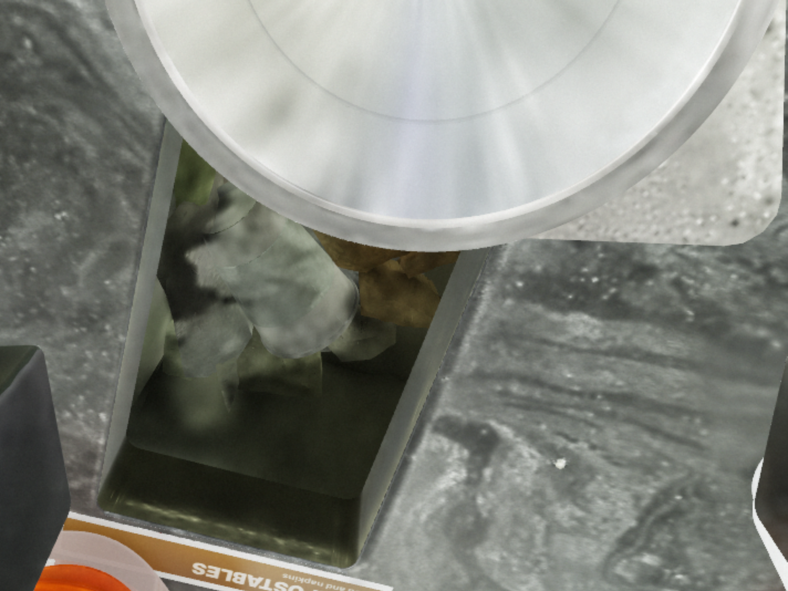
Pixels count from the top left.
In the plane normal to the approach direction, the tool must move to align with the metal filter cone at (662, 76) by 4.6 cm to the right and 2.5 cm up.
Depth aside, aligning with the coffee dripper needs a move of 3.6 cm to the right and 2.7 cm up.
The range from the camera to point (267, 94) is 15.6 cm.
From the fingertips, the distance to point (55, 344) comes to 31.1 cm.
Aligning the fingers with point (267, 94), as seen in the wrist camera, takes a vertical move of 2.0 cm up.
Compared with the jaws, point (480, 319) is off to the right.
Depth-wise, along the approach, the metal filter cone at (662, 76) lies in front of the fingers by 6.2 cm.
By my estimate, the coffee dripper is 15.8 cm from the camera.
